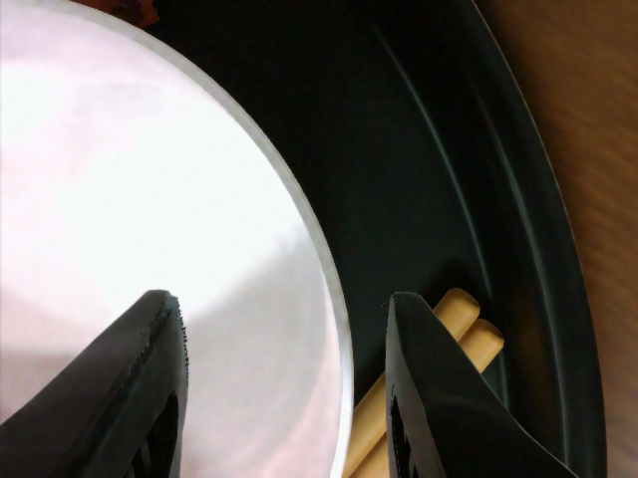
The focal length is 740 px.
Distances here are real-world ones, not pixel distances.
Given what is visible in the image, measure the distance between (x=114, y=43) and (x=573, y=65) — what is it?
88mm

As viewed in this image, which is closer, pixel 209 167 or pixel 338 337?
pixel 338 337

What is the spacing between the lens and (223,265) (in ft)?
0.524

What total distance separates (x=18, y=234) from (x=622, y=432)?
140 millimetres

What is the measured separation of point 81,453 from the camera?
0.061m

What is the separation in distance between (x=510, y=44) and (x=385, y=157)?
0.034 metres

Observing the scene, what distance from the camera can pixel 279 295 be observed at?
0.158 meters

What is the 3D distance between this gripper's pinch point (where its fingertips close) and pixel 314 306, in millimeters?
55

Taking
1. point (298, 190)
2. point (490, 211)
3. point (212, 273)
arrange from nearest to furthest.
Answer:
point (298, 190)
point (490, 211)
point (212, 273)

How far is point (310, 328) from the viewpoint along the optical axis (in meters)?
0.156

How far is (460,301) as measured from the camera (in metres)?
0.146

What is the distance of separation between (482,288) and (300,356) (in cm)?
4.1

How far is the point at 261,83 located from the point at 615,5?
7.2 centimetres

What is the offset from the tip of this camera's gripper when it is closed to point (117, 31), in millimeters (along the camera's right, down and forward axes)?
(-25, -43, 9)

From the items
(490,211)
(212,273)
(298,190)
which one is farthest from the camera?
(212,273)

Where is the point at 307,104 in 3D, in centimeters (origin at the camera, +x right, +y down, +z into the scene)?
(-0.2, -2.8, 15.4)

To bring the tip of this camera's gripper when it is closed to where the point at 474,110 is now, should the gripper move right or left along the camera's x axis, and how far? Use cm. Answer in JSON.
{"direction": "right", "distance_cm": 3.2}

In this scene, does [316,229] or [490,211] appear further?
[490,211]

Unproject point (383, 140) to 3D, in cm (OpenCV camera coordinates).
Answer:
(1.3, -2.0, 15.2)

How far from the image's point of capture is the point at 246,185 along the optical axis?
0.510 feet

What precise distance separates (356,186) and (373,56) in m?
0.027

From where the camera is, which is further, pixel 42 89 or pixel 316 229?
pixel 42 89

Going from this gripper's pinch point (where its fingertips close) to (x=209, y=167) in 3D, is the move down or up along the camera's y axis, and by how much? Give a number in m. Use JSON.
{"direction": "up", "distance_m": 0.028}

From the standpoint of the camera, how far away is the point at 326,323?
14.8 cm

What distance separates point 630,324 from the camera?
15.3 centimetres

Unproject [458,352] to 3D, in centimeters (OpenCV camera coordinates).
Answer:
(1.5, 1.2, 7.9)

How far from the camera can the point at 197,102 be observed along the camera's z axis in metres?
0.144
